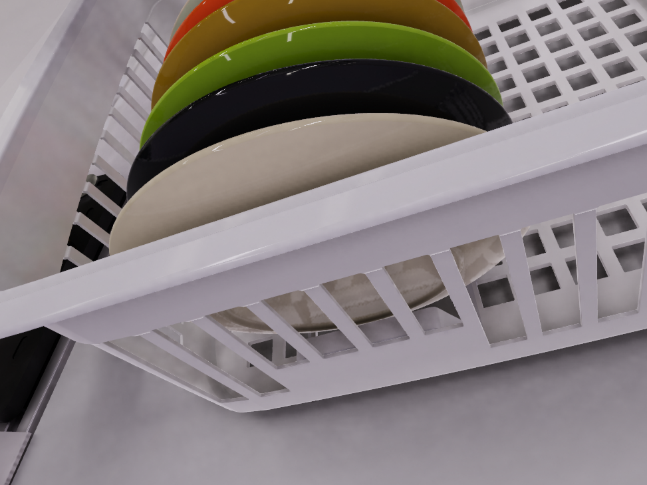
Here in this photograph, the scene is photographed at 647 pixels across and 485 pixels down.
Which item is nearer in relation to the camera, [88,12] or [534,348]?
[534,348]

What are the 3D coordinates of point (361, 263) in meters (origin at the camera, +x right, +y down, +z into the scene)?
(0.011, 0.006, 0.154)

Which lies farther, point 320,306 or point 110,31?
point 110,31

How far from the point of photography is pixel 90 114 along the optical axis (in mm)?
277

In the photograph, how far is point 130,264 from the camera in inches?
5.44

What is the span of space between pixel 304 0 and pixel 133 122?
377mm

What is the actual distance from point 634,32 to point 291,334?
0.904ft

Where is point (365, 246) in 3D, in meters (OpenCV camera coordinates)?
(0.012, 0.001, 0.148)

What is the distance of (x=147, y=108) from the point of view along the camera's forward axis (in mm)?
518

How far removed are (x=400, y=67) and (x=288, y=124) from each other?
0.042 m

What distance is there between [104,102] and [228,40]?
0.433 feet

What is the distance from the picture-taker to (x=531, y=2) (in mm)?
359

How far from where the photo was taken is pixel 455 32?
0.661 feet

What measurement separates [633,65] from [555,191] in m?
0.214

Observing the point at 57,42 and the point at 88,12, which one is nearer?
the point at 57,42

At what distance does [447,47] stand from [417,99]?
33 mm

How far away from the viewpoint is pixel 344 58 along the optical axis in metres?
0.166

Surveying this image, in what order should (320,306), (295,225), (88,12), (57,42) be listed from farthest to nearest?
1. (88,12)
2. (57,42)
3. (320,306)
4. (295,225)

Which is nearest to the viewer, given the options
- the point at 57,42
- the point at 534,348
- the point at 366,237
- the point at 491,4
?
the point at 366,237

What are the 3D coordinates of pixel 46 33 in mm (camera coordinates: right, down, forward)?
(-402, -303, 775)

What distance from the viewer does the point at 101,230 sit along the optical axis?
250 mm

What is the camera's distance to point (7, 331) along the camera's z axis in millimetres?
144

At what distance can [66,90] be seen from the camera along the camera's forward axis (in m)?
0.266
